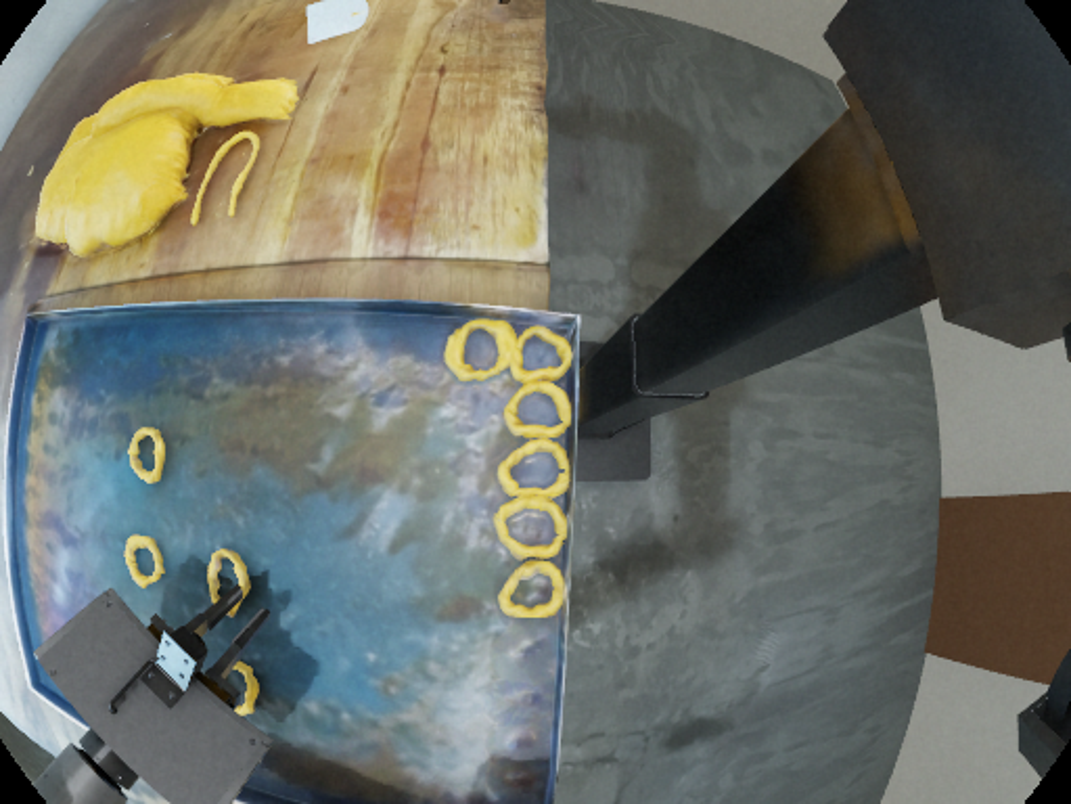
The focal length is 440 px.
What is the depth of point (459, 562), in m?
0.35
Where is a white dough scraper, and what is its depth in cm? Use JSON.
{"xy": [350, 11], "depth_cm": 44.0}
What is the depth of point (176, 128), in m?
0.34
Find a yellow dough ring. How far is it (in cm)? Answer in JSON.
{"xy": [496, 327], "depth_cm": 37.7}
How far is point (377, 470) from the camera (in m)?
0.35
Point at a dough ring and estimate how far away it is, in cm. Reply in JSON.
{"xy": [557, 599], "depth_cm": 34.1}
